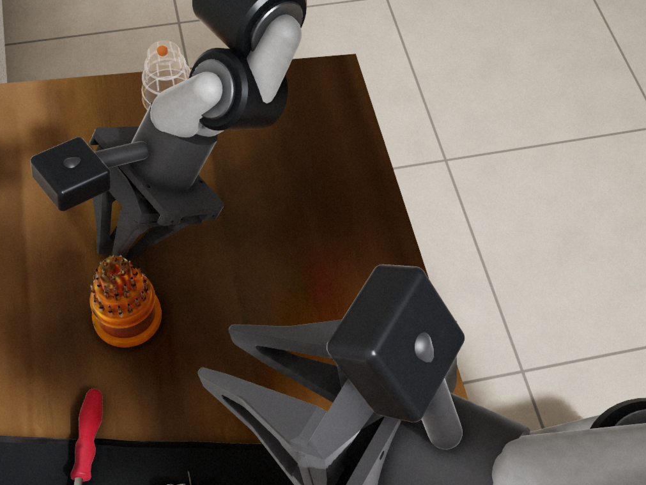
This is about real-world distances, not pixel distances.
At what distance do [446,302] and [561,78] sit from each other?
59.6 cm

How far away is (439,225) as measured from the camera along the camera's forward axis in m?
1.723

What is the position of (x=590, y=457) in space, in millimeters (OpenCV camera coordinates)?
(102, 82, 358)

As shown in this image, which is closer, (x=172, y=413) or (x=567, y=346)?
(x=172, y=413)

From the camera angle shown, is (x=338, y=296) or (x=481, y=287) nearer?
(x=338, y=296)

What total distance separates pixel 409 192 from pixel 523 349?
1.205ft

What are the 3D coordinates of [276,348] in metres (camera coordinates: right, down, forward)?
(-0.021, 0.049, 0.437)

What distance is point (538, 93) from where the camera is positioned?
75.01 inches

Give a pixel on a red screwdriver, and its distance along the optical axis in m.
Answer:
[90, 430], 0.704 m

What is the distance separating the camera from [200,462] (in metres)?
0.707

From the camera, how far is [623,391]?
1565 millimetres

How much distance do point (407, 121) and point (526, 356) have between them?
53.5 cm

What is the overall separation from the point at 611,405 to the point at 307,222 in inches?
36.16

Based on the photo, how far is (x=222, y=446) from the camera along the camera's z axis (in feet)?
2.341

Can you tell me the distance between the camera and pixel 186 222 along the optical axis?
748mm

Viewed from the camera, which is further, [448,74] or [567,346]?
[448,74]

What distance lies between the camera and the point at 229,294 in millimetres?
787

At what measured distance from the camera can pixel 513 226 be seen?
1.730 metres
